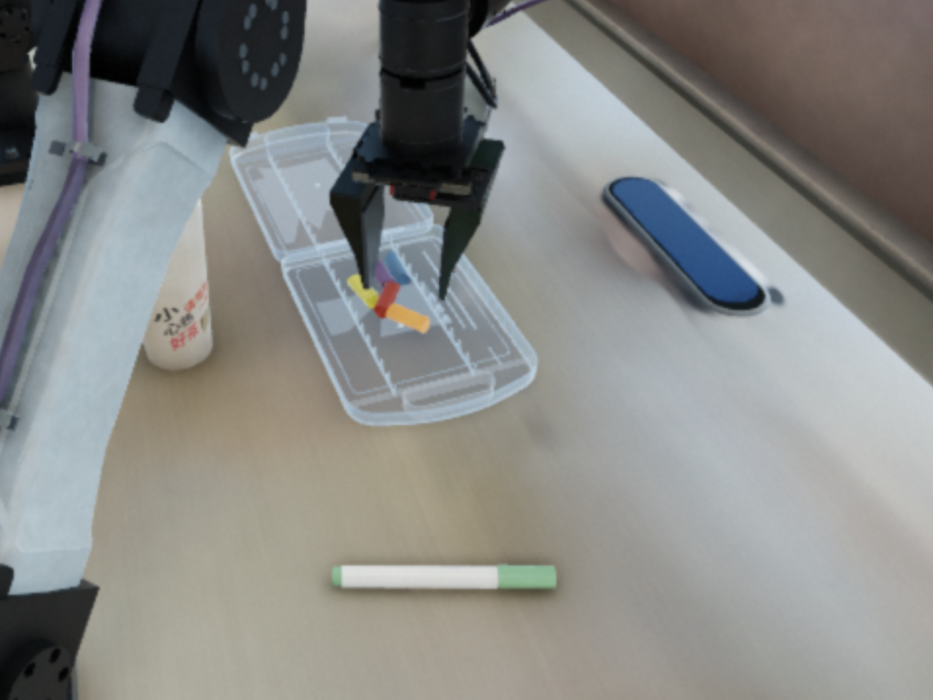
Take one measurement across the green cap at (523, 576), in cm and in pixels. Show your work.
Real size ≈ 3.2 cm
Opposite edges: (497, 576), (555, 576)
Apparent size = 555 - 497 = 58 px
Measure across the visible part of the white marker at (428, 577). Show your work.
Real size ≈ 9.3 cm
Opposite edges: (332, 577), (497, 577)
Apparent size = 497 - 332 = 165 px
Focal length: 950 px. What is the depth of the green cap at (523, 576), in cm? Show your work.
Depth = focal length · real size / apparent size = 950 · 3.2 / 58 = 52.4 cm
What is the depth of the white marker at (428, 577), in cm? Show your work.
Depth = focal length · real size / apparent size = 950 · 9.3 / 165 = 53.5 cm
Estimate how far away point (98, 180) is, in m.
0.357
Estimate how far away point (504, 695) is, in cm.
49.3
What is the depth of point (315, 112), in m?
1.004
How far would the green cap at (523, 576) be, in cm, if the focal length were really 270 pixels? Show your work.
Depth = focal length · real size / apparent size = 270 · 3.2 / 58 = 14.9 cm
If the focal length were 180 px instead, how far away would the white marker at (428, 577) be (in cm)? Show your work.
Depth = focal length · real size / apparent size = 180 · 9.3 / 165 = 10.1 cm
